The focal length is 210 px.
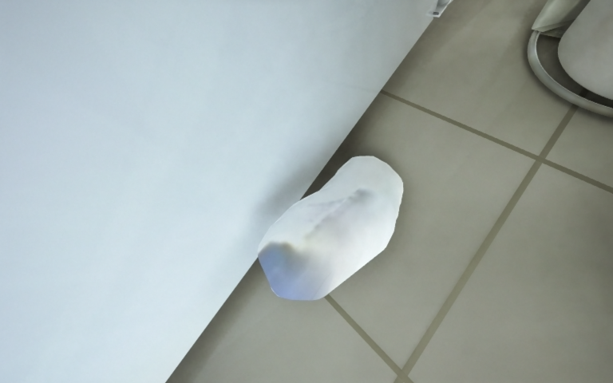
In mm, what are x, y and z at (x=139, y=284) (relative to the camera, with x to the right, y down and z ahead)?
(-59, 33, 76)

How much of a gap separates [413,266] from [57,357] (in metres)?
0.157

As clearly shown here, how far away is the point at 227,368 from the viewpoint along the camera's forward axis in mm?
137

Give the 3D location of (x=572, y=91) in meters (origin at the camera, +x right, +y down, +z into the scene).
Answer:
(0.185, -0.070, 0.149)

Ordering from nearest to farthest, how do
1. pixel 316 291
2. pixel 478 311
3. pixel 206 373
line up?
pixel 316 291, pixel 478 311, pixel 206 373

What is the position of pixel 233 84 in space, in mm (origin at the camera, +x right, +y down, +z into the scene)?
(-23, -33, 67)

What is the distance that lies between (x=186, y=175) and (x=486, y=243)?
0.161 meters

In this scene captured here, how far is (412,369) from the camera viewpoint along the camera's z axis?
115 millimetres

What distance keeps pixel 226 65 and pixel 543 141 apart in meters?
0.196

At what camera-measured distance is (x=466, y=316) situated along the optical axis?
4.63 inches

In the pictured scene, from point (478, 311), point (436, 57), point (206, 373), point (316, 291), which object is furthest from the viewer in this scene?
point (436, 57)

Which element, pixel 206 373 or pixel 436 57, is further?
pixel 436 57

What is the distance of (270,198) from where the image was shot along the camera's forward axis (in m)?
0.117

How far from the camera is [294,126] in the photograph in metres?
0.102

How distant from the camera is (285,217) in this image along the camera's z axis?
105 mm

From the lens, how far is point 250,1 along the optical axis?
0.059m

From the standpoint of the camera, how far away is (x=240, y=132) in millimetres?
79

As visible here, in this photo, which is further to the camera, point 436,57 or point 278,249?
point 436,57

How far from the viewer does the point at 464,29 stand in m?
0.193

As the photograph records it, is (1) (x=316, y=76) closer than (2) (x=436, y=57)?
Yes

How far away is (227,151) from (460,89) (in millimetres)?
189

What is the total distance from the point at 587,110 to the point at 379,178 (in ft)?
0.501
